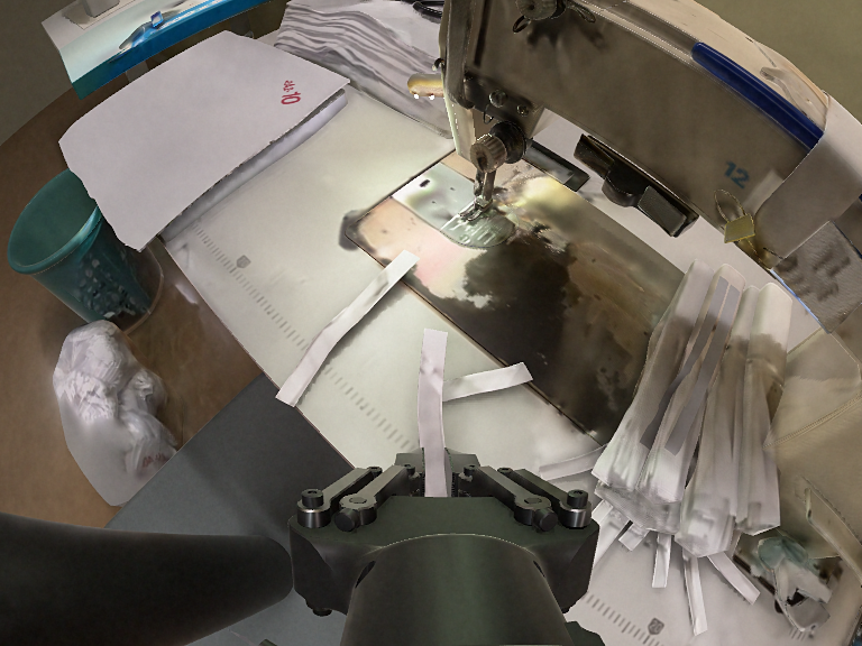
**Question:** How far does the hand have to reach forward to get level with the small grey strip seen at (716,348)?
**Answer:** ~0.4 inches.

**Question:** what depth is the long loose strip seen at (350,319) at
**Answer:** ~11.2 inches.

**Question:** What's the offset between my fingertips and the white fabric panel seen at (190,112), per axis of my own frame?
**Answer:** Left 10.6 inches, up 12.1 inches, forward 6.4 inches.

**Question:** the move, not forward, that aims the claw at the long loose strip seen at (350,319)?
**Answer:** Left 2.1 inches, up 2.9 inches.

**Question:** The small grey strip seen at (716,348) — how much sideways and how much up or down to line up?
**Answer:** Right 7.6 inches, up 2.1 inches.

